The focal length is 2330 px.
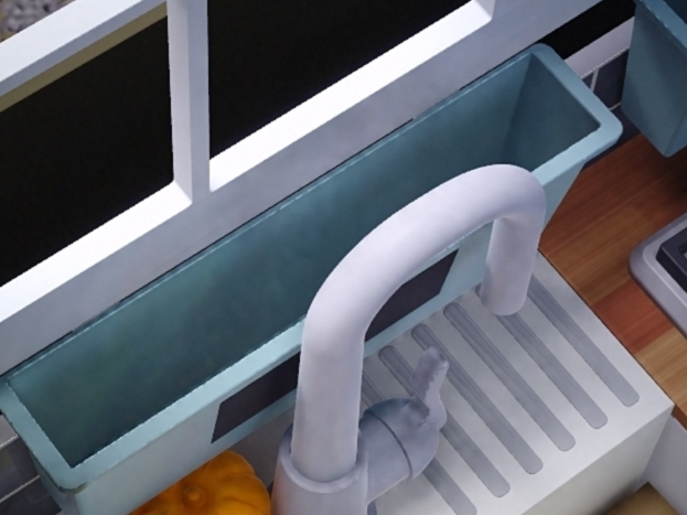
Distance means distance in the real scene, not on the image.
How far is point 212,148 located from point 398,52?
19.4 cm

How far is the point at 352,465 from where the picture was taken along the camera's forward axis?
36.01 inches

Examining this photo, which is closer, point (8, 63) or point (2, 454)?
point (8, 63)

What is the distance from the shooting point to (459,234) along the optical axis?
80.5 centimetres

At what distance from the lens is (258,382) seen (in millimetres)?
880

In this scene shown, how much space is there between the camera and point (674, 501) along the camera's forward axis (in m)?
1.073

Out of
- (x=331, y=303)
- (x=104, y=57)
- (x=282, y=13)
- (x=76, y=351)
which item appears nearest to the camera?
(x=331, y=303)

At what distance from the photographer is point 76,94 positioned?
933 millimetres

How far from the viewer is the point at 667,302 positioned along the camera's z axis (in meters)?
1.031

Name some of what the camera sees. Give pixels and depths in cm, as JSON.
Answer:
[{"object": "tap lever", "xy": [415, 440], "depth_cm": 95.0}, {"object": "tap spout", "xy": [478, 196], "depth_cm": 80.5}]

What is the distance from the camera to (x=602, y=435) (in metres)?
1.007

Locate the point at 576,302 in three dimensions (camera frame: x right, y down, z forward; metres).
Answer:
(0.104, 0.020, 1.038)

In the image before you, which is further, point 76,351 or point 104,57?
point 104,57

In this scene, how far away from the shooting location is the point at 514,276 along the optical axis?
0.881 metres

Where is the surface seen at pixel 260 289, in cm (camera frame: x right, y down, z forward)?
(-3.3, 1.3, 92.2)

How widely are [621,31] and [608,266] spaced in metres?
0.113

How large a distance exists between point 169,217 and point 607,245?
0.938 ft

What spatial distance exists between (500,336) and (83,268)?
0.264 m
